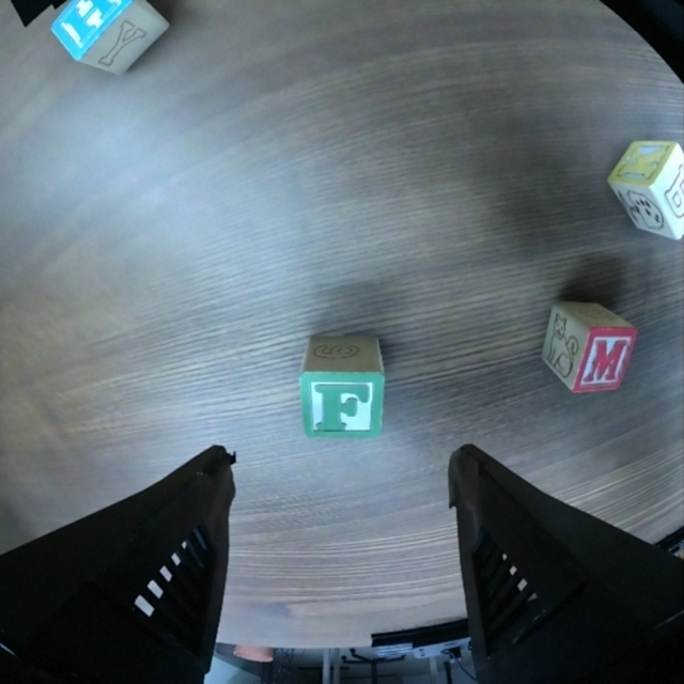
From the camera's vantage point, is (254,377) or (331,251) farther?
(254,377)

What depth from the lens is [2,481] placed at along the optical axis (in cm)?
22.3

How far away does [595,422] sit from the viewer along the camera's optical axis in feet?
0.554

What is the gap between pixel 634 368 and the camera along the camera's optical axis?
152 mm

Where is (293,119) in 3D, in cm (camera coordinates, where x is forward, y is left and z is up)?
(10.8, 1.8, 8.1)

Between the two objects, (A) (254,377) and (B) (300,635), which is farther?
(B) (300,635)

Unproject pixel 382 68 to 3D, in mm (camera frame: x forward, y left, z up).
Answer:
(99, -15, 99)

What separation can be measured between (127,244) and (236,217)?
0.053 m

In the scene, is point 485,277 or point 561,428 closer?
point 485,277

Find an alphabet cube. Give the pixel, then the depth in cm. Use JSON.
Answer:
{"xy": [581, 359], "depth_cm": 11.6}

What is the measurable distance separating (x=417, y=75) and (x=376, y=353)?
0.108 meters

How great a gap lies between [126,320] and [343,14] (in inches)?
6.33

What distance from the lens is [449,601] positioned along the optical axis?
0.272 meters

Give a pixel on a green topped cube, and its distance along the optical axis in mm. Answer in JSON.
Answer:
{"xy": [355, 374], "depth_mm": 119}

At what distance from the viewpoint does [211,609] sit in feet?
0.214

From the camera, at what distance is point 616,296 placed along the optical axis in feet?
0.442

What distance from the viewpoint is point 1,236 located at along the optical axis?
0.397ft

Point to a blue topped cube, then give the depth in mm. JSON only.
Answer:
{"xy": [108, 29], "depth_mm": 65}

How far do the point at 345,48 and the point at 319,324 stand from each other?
111 millimetres

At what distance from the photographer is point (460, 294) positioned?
0.450 ft
